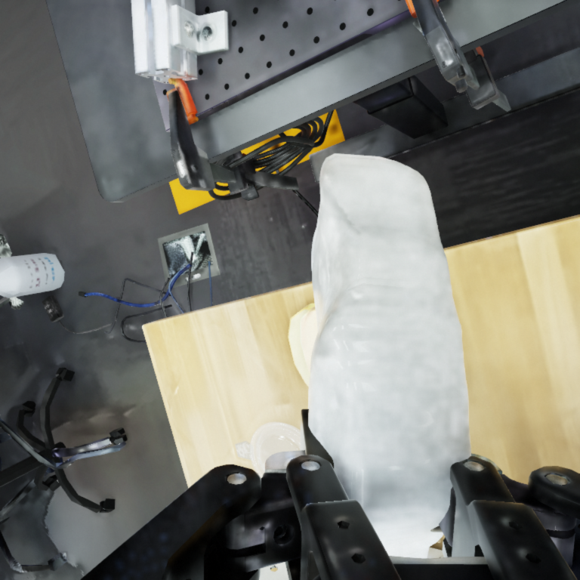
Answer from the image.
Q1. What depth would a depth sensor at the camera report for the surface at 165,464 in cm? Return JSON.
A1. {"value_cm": 177.0}

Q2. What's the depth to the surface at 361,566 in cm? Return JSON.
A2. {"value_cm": 7.8}

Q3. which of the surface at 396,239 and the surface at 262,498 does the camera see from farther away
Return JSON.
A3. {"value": "surface at 396,239"}

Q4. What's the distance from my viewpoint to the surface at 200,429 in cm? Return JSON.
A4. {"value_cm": 62.1}

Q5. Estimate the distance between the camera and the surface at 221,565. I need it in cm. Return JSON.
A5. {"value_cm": 11.2}

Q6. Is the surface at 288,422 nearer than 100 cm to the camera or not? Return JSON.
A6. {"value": true}

